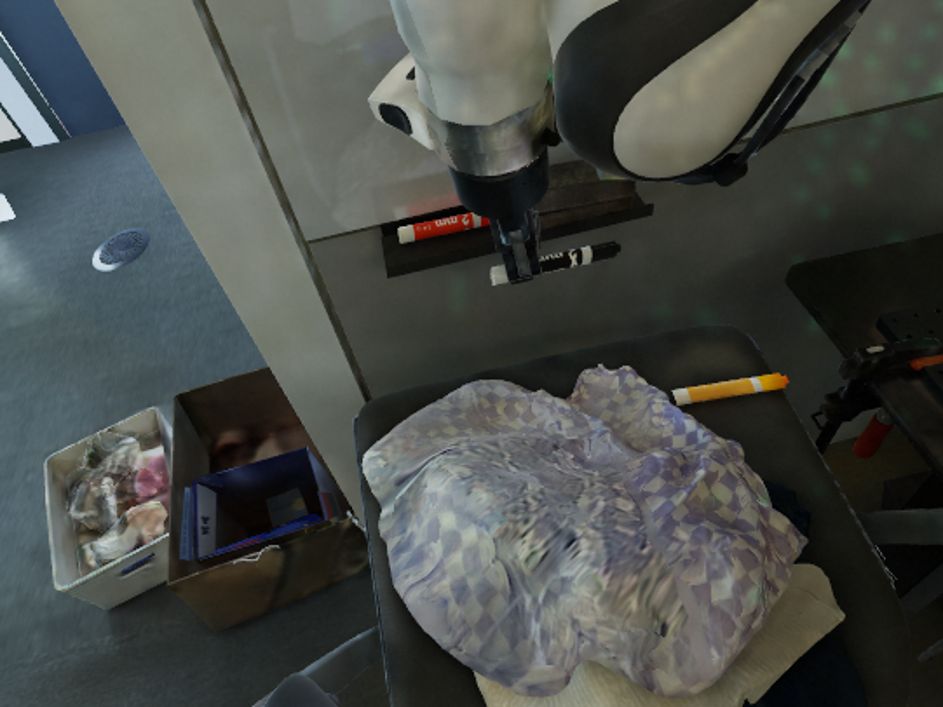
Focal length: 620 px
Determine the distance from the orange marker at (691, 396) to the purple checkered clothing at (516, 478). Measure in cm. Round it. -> 25 cm or so.
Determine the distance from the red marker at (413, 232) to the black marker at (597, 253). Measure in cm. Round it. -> 23 cm or so.
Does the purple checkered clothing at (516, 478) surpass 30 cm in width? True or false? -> True.
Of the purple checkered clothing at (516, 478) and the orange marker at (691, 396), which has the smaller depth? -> Pretty sure it's the purple checkered clothing.
